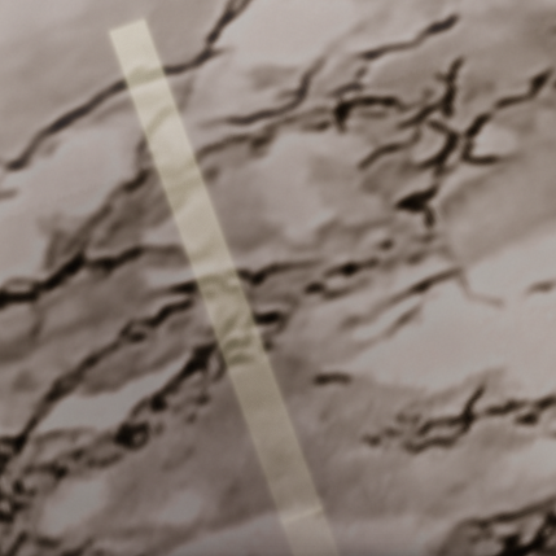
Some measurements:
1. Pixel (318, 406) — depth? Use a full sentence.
Pixel (318, 406) appears at a camera distance of 5.1 in.
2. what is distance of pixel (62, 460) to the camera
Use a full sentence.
The depth of pixel (62, 460) is 5.0 in.
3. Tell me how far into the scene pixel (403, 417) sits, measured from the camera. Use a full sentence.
Along the camera's viewing axis, pixel (403, 417) is 5.1 in out.
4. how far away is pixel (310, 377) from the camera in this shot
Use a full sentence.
In this image, the depth of pixel (310, 377) is roughly 5.1 in.
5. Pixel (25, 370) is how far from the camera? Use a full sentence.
From the lens, pixel (25, 370) is about 5.1 in away.
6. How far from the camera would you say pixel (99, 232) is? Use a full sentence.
From where the picture was taken, pixel (99, 232) is about 5.4 in away.
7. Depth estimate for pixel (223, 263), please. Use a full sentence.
The scene depth at pixel (223, 263) is 5.3 in.
